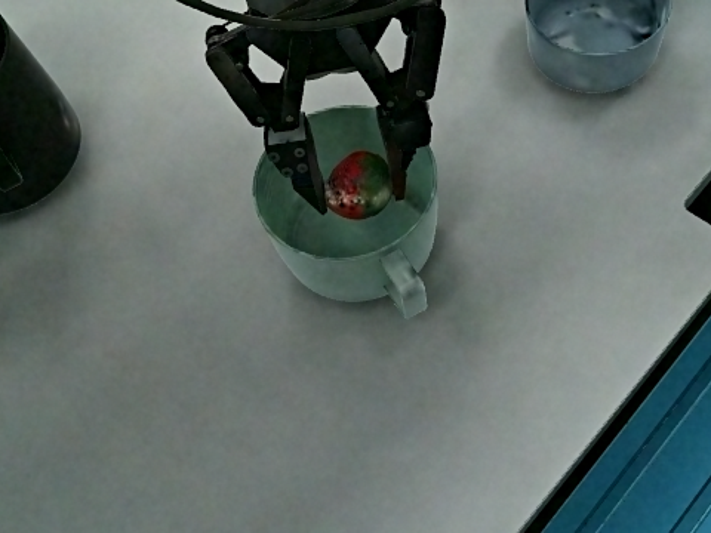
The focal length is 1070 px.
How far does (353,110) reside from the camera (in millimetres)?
746

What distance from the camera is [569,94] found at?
82.7cm

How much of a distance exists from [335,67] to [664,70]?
1.079ft

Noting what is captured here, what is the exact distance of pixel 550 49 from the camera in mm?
791

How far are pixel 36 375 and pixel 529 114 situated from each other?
1.356 feet

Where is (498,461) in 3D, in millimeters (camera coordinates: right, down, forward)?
(93, 127, 694)

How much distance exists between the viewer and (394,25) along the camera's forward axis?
88.2 cm

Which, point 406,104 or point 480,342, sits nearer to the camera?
point 406,104

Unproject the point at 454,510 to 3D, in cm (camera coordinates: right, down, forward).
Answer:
(6.3, 15.6, 68.3)

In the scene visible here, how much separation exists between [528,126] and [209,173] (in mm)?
249

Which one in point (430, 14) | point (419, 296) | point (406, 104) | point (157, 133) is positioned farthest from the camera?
point (157, 133)

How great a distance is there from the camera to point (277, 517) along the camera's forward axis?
0.696 m

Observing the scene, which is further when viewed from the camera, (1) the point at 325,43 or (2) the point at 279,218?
(2) the point at 279,218

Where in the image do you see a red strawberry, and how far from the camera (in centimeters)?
[356, 196], 67.6 centimeters

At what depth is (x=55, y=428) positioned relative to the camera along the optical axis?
0.748m

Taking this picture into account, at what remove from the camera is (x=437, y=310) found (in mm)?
752

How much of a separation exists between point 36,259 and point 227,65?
286 mm

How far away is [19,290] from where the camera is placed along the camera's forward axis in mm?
805
